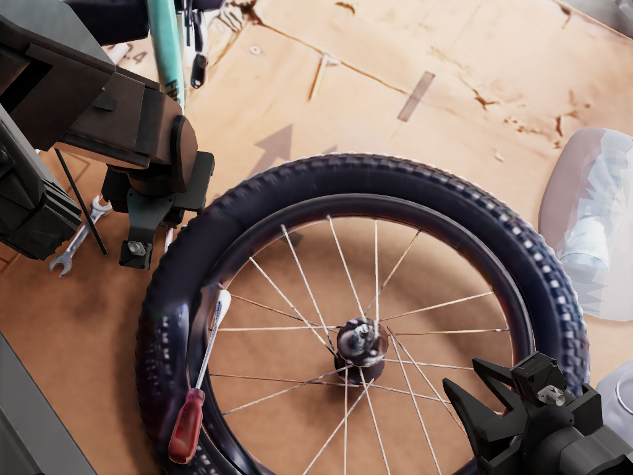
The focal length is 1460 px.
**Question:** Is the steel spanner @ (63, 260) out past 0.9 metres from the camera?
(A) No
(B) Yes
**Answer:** (B)

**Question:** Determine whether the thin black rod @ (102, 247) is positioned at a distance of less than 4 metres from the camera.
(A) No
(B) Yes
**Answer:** (B)

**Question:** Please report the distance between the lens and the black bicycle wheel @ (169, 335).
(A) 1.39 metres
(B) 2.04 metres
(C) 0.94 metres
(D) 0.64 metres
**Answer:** (A)

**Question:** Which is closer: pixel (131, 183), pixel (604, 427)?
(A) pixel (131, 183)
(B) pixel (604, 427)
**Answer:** (B)

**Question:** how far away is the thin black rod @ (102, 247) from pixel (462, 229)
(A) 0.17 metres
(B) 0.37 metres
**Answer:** (B)

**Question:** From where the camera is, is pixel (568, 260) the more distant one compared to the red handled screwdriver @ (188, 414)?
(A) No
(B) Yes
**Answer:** (B)

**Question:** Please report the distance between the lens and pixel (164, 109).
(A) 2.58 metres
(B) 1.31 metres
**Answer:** (B)

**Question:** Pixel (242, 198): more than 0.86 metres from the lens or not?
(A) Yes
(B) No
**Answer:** (A)

